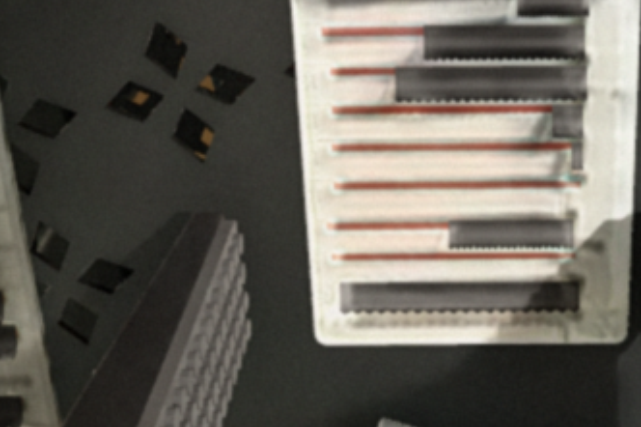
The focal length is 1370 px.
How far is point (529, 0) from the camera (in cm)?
19.9
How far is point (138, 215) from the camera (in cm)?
21.6
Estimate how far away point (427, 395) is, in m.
0.231
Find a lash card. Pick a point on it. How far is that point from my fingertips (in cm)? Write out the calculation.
Where the fingertips would meet: pixel (448, 259), depth ≈ 21.0 cm
Lash card: pixel (400, 2), depth ≈ 20.0 cm
Ahead = object depth - fingertip depth = 20.0 - 21.0 = -1.0 cm
Right of the fingertips ≈ -0.7 cm
Down from the fingertips ≈ -3.8 cm
Total distance = √(ahead² + right² + down²) = √((-1.0)² + (-0.7)² + (-3.8)²) = 4.0 cm
